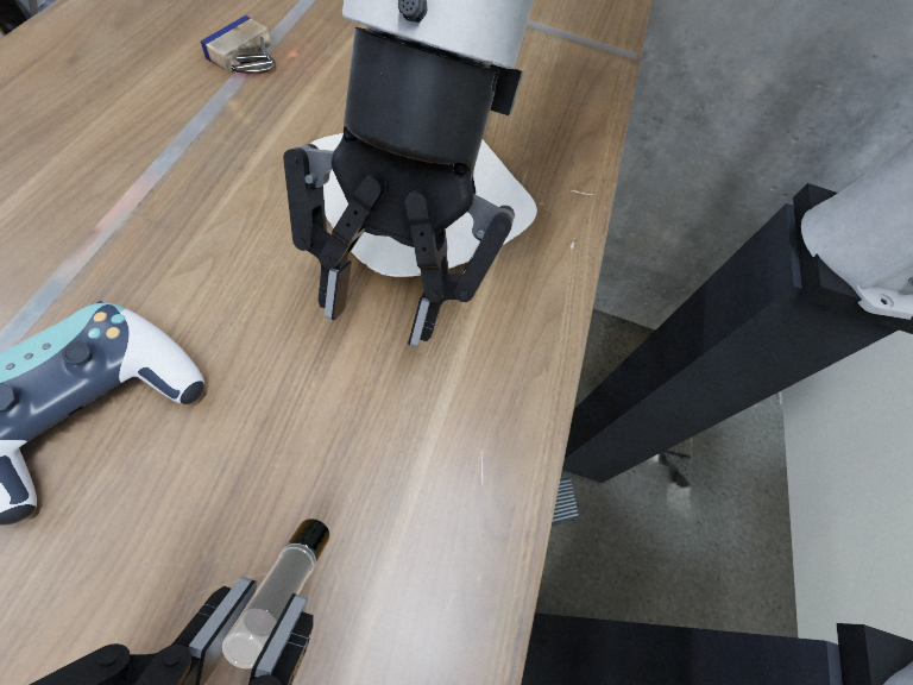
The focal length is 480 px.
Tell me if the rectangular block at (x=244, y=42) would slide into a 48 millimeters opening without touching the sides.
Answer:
no
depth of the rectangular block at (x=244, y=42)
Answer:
approximately 576 millimeters
